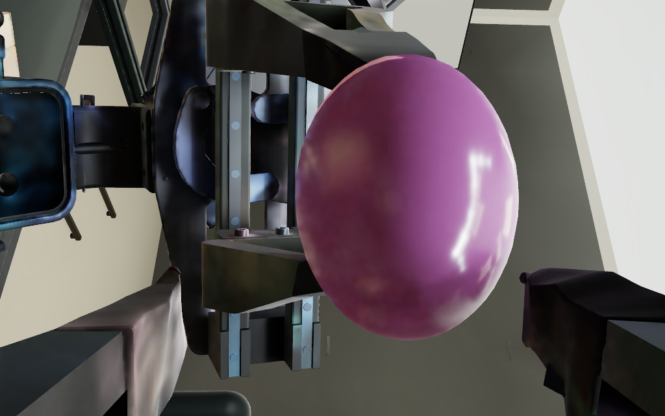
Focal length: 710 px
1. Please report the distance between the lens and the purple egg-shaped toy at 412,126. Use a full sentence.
The purple egg-shaped toy at 412,126 appears at a camera distance of 4.4 in.
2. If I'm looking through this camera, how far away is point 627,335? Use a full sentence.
In camera coordinates, point 627,335 has a depth of 3.4 in.
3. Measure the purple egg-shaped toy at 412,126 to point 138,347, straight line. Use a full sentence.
From the purple egg-shaped toy at 412,126 to point 138,347 it is 2.1 in.
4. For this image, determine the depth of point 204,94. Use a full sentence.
The camera sees point 204,94 at a depth of 8.8 in.
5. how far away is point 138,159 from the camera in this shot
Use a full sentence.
Looking through the camera, point 138,159 is about 9.7 in away.
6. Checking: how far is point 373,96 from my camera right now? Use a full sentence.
In this image, the depth of point 373,96 is roughly 4.7 in.
